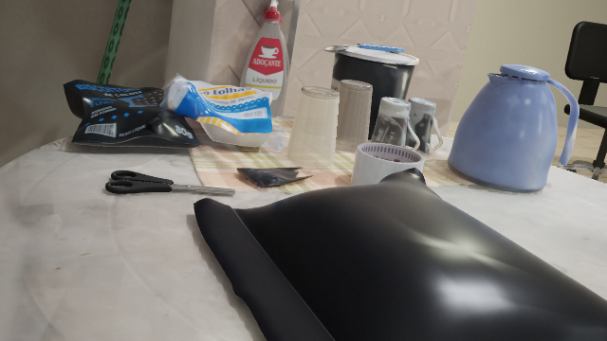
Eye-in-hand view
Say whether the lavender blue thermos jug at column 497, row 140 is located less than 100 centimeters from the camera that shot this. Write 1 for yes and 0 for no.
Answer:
1
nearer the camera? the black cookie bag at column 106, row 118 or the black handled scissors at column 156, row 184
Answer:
black handled scissors
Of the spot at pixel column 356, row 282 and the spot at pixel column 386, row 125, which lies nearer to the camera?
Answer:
spot at pixel column 356, row 282
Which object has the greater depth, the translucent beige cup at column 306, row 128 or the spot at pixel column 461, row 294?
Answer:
translucent beige cup at column 306, row 128
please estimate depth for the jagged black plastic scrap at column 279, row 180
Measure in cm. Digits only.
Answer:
73.2
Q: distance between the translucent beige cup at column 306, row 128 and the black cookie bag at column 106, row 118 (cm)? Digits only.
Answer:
26.3
